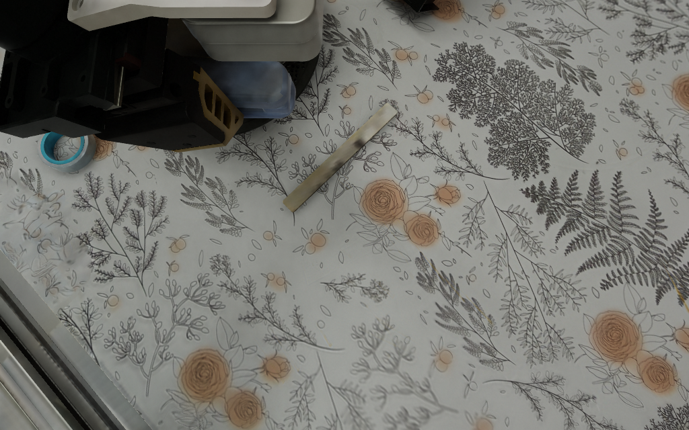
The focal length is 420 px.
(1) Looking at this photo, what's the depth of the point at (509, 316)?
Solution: 13.4 in.
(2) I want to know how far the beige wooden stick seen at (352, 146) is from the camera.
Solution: 14.5 in.
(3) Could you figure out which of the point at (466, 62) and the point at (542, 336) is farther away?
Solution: The point at (466, 62).
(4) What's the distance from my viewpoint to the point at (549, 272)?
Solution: 13.7 in.
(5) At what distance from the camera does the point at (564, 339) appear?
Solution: 13.3 in.
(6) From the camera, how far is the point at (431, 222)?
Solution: 14.1 in.
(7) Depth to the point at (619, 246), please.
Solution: 13.9 in.
